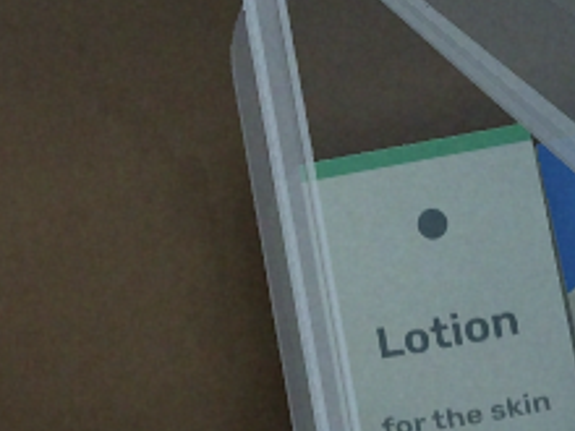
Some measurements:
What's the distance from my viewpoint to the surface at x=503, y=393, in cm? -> 19.1 cm
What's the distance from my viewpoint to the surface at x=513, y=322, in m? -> 0.193 m
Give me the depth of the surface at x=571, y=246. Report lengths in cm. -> 19.9 cm
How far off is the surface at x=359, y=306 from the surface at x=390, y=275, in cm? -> 0.5 cm
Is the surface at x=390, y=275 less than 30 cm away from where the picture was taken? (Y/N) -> Y
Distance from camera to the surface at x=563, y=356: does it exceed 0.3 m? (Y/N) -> N
